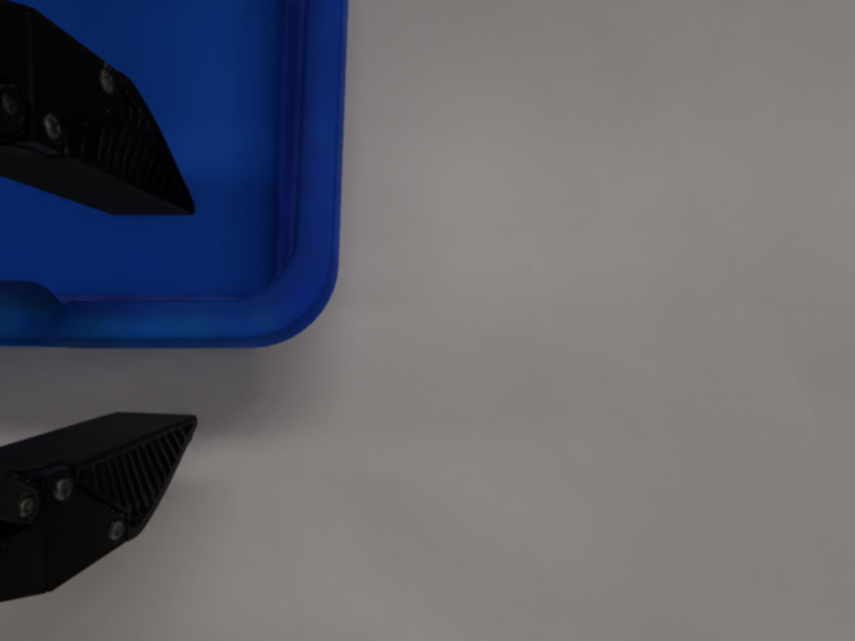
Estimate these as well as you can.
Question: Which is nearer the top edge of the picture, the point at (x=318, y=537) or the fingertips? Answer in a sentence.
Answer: The fingertips are closer to the top edge than the point at (x=318, y=537).

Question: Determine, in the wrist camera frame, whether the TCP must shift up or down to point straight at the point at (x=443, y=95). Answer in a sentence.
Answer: Camera frame says up.

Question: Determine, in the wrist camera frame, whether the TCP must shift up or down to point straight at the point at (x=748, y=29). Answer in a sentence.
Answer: Camera frame says up.

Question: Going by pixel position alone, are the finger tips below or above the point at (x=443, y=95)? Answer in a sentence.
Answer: The finger tips appear below the point at (x=443, y=95) in the image.

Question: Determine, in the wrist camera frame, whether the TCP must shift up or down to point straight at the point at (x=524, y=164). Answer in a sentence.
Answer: Camera frame says up.

